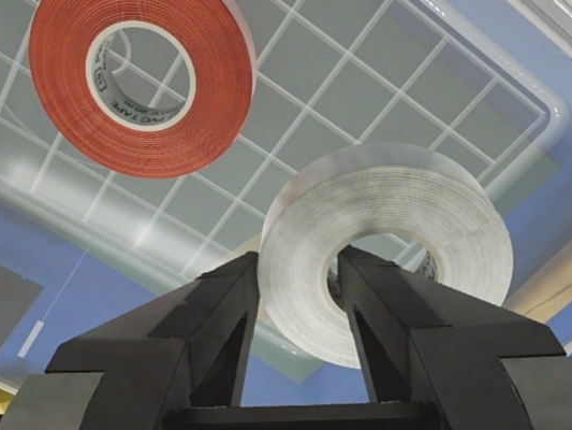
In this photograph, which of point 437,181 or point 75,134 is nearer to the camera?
point 437,181

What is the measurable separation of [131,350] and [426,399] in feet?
0.164

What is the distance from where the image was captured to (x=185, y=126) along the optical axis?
0.170 meters

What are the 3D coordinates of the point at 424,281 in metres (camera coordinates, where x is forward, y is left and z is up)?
(0.116, -0.032, -0.015)

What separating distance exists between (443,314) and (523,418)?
25mm

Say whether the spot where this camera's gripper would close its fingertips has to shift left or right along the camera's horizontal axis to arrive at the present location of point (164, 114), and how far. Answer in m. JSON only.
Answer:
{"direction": "left", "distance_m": 0.047}

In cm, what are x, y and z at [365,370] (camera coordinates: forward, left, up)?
(13.1, -2.1, -4.0)

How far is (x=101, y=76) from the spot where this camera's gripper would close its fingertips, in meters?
0.089

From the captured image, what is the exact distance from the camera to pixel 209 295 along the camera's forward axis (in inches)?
4.57

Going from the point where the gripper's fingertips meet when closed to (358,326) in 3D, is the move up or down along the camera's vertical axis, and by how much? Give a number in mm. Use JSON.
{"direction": "down", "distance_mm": 18}

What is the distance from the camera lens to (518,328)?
0.087 m

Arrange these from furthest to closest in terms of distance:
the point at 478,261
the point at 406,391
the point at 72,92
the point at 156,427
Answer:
the point at 72,92 → the point at 478,261 → the point at 406,391 → the point at 156,427

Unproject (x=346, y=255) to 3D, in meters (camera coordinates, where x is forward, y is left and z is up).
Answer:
(0.145, -0.017, -0.012)

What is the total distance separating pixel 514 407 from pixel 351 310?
0.233 feet

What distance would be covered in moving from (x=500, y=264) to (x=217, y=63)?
104mm

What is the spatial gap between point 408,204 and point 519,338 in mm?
56

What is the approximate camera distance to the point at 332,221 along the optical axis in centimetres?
13.9

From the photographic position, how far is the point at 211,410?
0.086 metres

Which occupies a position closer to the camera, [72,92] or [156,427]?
[156,427]

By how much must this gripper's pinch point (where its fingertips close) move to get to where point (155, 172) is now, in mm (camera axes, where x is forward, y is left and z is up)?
(16, 51, 27)

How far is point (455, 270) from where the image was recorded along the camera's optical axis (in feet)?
0.476

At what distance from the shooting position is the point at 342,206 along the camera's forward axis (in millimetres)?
137

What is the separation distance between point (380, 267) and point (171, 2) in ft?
0.323

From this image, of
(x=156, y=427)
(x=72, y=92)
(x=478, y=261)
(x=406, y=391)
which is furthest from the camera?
(x=72, y=92)

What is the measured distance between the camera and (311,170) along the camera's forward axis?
0.143m

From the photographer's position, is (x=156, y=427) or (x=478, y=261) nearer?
(x=156, y=427)

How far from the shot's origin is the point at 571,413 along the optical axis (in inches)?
2.83
